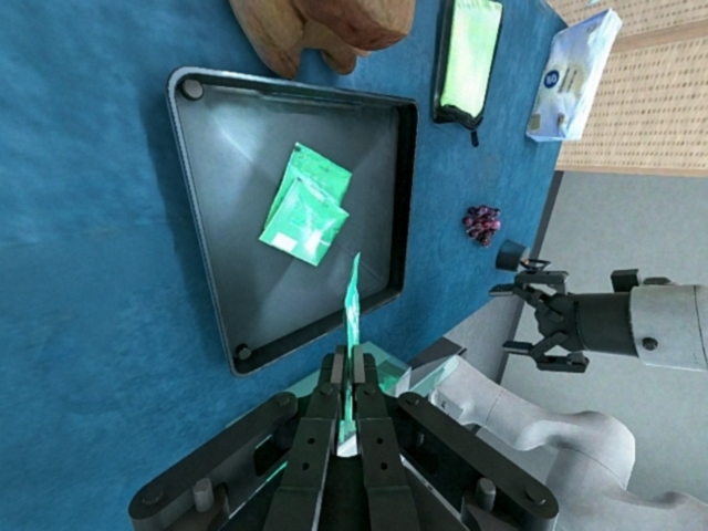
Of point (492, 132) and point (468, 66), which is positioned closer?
point (468, 66)

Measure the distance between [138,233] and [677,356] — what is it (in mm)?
509

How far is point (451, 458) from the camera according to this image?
97 millimetres

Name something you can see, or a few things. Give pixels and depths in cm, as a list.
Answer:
- green tea sachet (324,175): 31.0 cm
- black tray (219,114): 22.7 cm
- white tissue pack (585,55): 55.9 cm

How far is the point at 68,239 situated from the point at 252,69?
0.640 ft

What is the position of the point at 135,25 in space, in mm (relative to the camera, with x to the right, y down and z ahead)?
(-147, -161, 186)

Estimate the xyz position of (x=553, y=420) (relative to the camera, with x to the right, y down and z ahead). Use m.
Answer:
(0.444, 0.346, 0.615)

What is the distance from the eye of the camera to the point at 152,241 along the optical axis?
9.03 inches

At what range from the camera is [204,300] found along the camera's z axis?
27.3 centimetres

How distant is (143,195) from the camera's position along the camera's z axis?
216mm

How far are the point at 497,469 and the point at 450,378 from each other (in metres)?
0.727

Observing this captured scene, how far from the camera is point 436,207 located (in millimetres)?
495

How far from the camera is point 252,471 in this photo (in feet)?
0.338

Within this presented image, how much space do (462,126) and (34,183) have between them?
0.524 meters

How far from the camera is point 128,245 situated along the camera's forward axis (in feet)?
0.721

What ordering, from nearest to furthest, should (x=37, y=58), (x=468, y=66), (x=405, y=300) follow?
1. (x=37, y=58)
2. (x=468, y=66)
3. (x=405, y=300)

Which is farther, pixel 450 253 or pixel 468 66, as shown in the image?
pixel 450 253

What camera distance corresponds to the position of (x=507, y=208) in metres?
0.715
